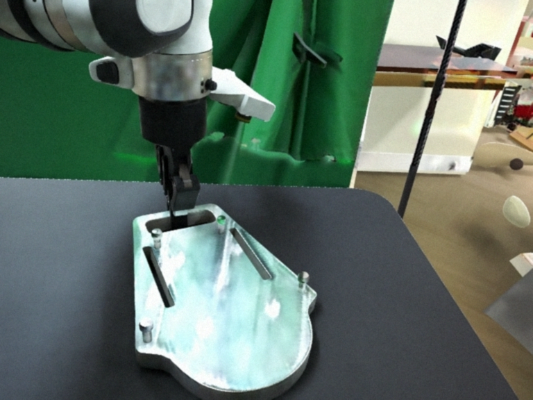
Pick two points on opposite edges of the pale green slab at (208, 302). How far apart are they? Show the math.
True span ≈ 18.3 cm
Edge pixels: (134, 304), (315, 300)
Span in the image = √((315 - 134)² + (304 - 300)²) = 181 px
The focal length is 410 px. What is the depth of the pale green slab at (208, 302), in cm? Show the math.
Depth = focal length × true span / span in the image = 410 × 18.3 / 181 = 41.5 cm
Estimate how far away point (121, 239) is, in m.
0.525
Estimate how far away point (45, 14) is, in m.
0.314
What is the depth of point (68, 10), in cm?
30.3
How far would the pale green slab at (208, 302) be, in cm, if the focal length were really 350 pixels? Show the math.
Depth = focal length × true span / span in the image = 350 × 18.3 / 181 = 35.4 cm
